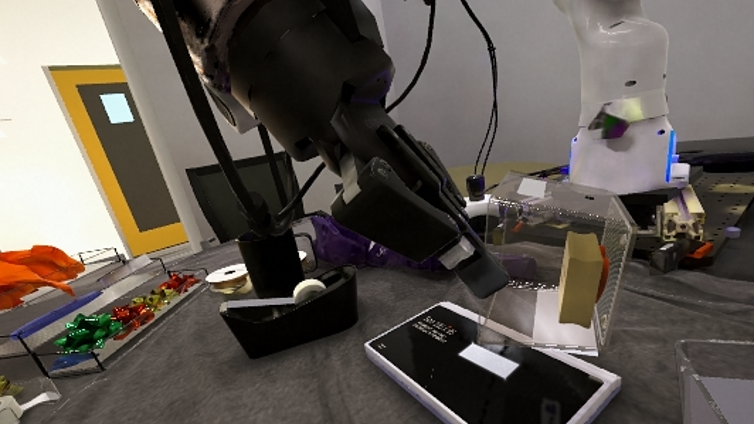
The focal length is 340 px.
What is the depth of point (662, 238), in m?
0.476
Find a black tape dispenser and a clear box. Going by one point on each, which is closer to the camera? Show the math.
Black tape dispenser: pixel (339, 308), depth ≈ 40.2 cm
Clear box: pixel (560, 301), depth ≈ 19.1 cm
Compare the depths: 19.1 < 40.2
Closer: clear box
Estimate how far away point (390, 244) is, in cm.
15.6
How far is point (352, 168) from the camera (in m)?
0.145
